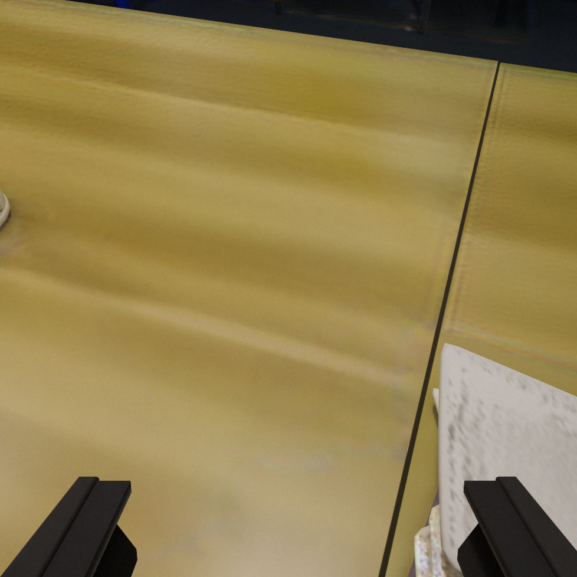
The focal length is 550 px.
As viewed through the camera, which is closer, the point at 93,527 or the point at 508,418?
the point at 93,527

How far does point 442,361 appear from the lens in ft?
1.284

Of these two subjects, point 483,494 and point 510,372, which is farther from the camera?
point 510,372

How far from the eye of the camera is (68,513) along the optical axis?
11.2 centimetres

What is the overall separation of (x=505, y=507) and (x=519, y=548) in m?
0.012

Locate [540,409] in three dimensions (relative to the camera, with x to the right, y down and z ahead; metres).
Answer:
(0.164, 0.080, 0.356)

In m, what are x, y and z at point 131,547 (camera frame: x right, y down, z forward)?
(-0.037, 0.061, 0.128)

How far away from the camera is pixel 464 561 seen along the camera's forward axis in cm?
12.5

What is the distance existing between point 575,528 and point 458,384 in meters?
0.107

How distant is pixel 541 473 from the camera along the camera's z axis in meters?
0.329

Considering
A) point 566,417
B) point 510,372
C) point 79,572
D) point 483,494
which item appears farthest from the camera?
point 510,372

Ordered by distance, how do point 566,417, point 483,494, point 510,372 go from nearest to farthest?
point 483,494, point 566,417, point 510,372

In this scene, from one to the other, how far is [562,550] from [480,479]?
246 millimetres

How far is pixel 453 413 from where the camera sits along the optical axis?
36.0cm

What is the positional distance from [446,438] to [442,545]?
65 millimetres

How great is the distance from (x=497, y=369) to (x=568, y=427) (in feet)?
0.189

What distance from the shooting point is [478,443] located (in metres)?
0.344

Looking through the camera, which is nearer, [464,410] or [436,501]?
[464,410]

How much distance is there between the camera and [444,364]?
38.8 centimetres

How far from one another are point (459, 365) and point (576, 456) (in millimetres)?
90

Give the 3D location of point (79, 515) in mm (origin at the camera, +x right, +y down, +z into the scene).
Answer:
(-43, 47, 113)

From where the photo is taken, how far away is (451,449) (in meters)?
0.344

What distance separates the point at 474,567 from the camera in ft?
0.396
